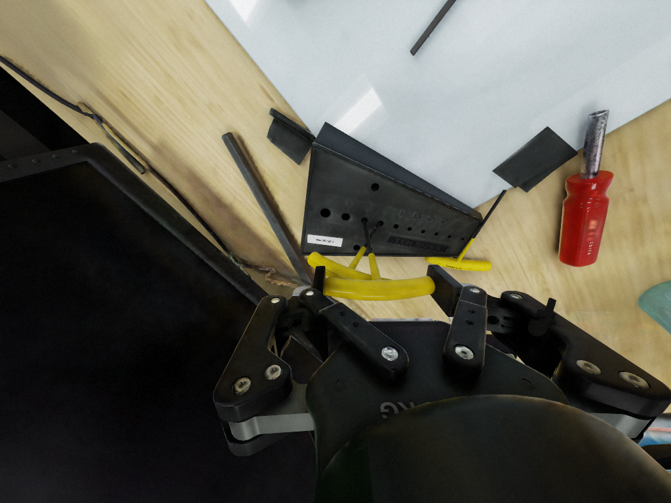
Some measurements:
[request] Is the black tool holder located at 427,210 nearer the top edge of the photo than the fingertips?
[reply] Yes.
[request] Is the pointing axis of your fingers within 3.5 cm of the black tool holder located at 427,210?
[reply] No.
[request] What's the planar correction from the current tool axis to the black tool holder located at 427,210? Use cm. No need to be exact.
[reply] 7 cm right; 4 cm up.
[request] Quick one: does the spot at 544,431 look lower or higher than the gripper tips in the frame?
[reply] Lower.
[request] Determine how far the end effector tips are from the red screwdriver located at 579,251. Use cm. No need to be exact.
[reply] 23 cm.
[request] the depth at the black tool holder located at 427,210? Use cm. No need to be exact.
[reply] 22 cm.
